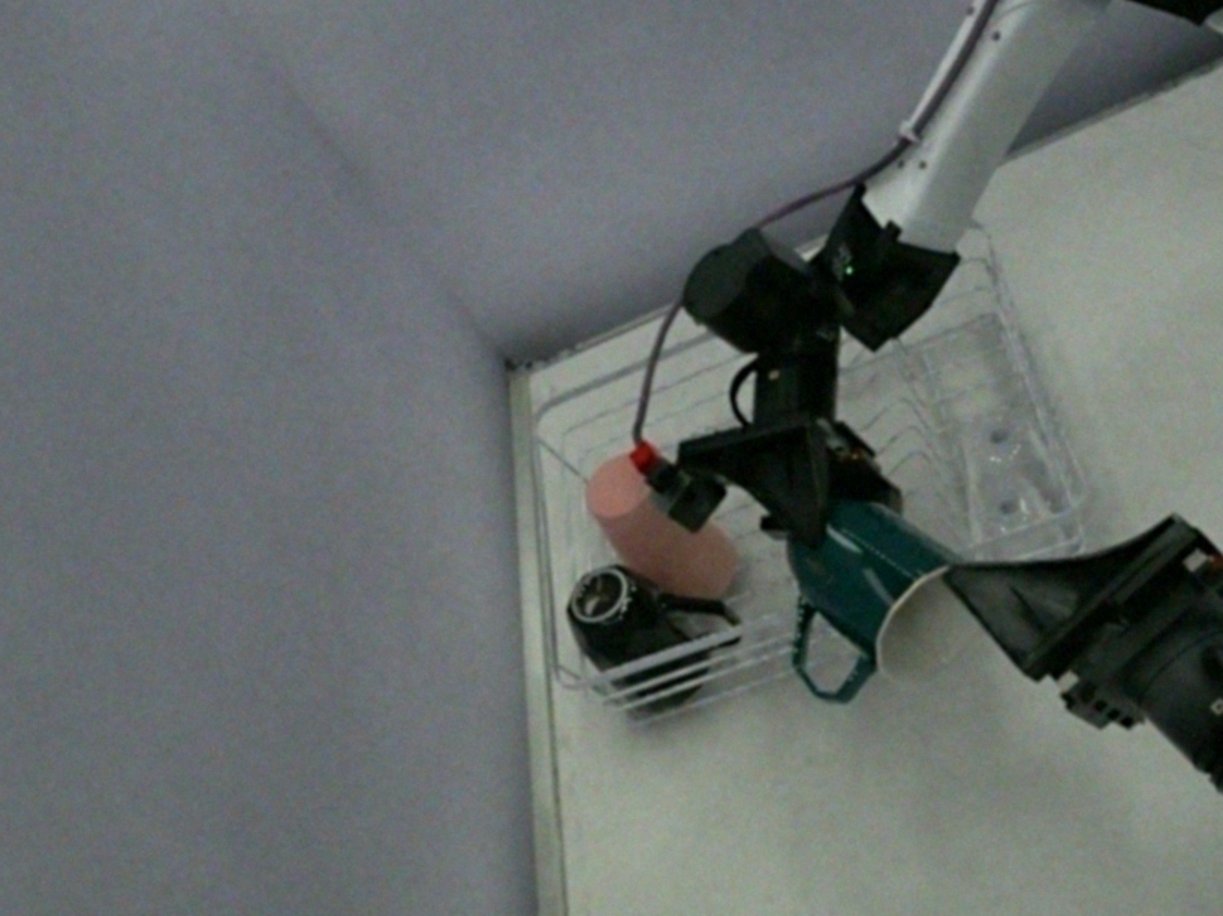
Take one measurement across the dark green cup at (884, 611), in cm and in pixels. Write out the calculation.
True size ≈ 11.0 cm
Endpoints: (879, 504), (888, 679)
Apparent size = √((888 − 879)² + (679 − 504)²) = 175 px
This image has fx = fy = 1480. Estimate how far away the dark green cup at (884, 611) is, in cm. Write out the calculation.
Depth = focal length × true size / apparent size = 1480 × 11.0 / 175 = 93.0 cm
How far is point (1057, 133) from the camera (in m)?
1.331
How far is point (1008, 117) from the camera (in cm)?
91.4
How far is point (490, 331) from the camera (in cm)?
155.0
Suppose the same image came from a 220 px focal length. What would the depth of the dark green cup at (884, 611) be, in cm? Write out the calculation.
Depth = focal length × true size / apparent size = 220 × 11.0 / 175 = 13.8 cm
